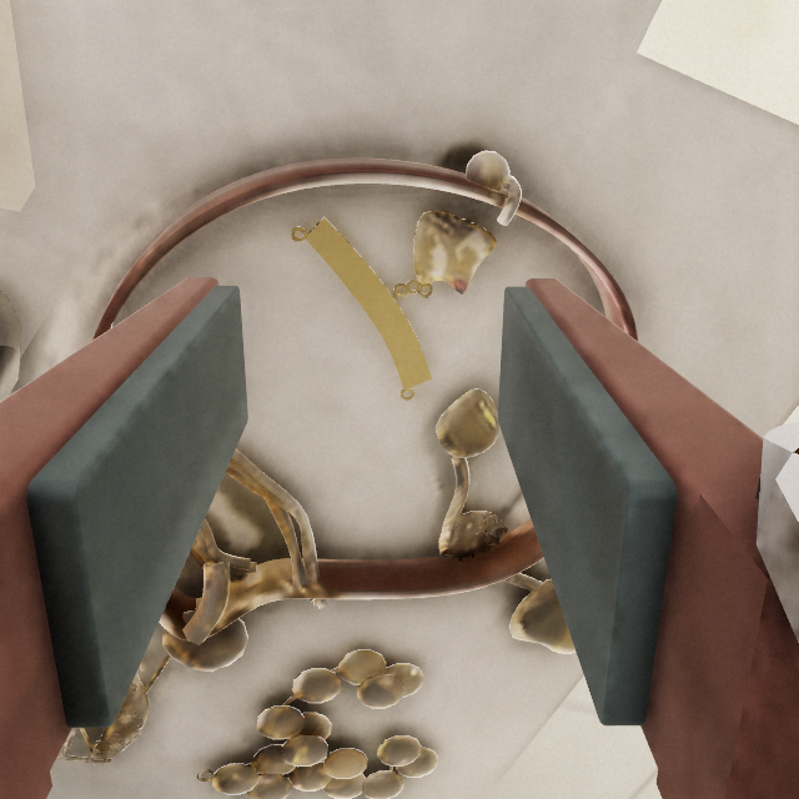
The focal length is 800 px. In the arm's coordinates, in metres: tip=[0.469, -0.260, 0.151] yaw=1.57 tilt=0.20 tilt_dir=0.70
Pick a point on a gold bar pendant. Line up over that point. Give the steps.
Gold bar pendant: at (342, 265)
Going straight down, the gripper lands at: (341, 232)
Offset right in the picture: about 0.000 m
Offset up in the picture: about -0.006 m
Picture right, in the arm's axes = (cos(yaw), sin(yaw)) = (cos(1.57), sin(1.57)) = (0.001, 1.000)
Picture up, in the arm's axes = (-sin(yaw), cos(yaw)) = (-1.000, 0.001)
Move = offset right * picture right + offset up * picture up = 0.000 * (0.001, 1.000) + (-0.006) * (-1.000, 0.001) = (0.006, 0.000) m
New position = tip + move = (0.469, -0.260) + (0.006, 0.000) = (0.475, -0.260) m
Distance to move = sqrt(0.006^2 + 0.000^2) = 0.006 m
Lined up before the move (within 0.02 m)? 0.006 < 0.02, so yes
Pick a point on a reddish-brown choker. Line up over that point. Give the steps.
Reddish-brown choker: at (191, 639)
Going straight down, the gripper lands at: (341, 232)
Offset right in the picture: about -0.038 m
Offset up in the picture: about -0.089 m
Picture right, in the arm's axes = (cos(yaw), sin(yaw)) = (cos(1.57), sin(1.57)) = (0.001, 1.000)
Picture up, in the arm's axes = (-sin(yaw), cos(yaw)) = (-1.000, 0.001)
Move = offset right * picture right + offset up * picture up = -0.038 * (0.001, 1.000) + (-0.089) * (-1.000, 0.001) = (0.089, -0.038) m
New position = tip + move = (0.469, -0.260) + (0.089, -0.038) = (0.558, -0.298) m
Distance to move = sqrt(0.089^2 + (-0.038)^2) = 0.097 m
Lined up before the move (within 0.02 m)? 0.097 >= 0.02, so no
